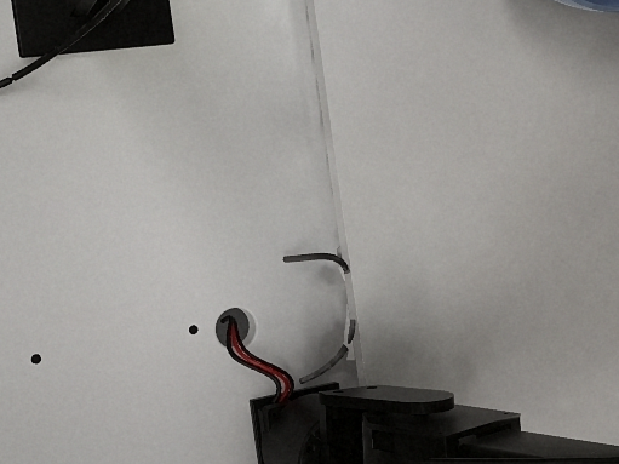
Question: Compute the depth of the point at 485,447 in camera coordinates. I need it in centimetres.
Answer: 47.5 centimeters

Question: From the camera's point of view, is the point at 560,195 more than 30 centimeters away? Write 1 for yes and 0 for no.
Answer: 1

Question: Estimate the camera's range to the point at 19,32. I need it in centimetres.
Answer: 56.0 centimeters

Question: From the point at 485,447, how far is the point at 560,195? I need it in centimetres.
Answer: 22.6 centimeters

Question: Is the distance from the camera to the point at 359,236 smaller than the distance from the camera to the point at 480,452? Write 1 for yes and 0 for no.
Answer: 0

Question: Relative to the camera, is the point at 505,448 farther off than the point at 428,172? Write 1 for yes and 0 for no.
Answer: 0

